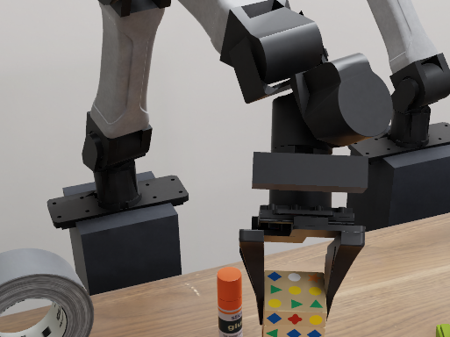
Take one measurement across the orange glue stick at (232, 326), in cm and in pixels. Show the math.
Actual span ≈ 2.5 cm
Edge pixels: (218, 326), (241, 326)
Apparent span = 241 - 218 = 23 px
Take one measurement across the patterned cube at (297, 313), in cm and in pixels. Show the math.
Actual span ≈ 5.7 cm
Edge pixels: (263, 312), (327, 314)
Apparent span = √((327 - 263)² + (314 - 312)²) = 64 px
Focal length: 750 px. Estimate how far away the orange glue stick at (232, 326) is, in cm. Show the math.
Distance from the camera = focal length · actual span / apparent span = 750 · 2.5 / 23 = 81.5 cm
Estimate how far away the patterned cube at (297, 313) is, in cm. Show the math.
Distance from the camera = focal length · actual span / apparent span = 750 · 5.7 / 64 = 66.8 cm
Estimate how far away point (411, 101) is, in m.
1.174
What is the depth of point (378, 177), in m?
1.243
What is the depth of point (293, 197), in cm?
65.0
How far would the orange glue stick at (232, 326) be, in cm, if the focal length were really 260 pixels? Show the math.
Distance from the camera = focal length · actual span / apparent span = 260 · 2.5 / 23 = 28.3 cm
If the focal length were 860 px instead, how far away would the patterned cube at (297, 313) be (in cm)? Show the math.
Distance from the camera = focal length · actual span / apparent span = 860 · 5.7 / 64 = 76.6 cm
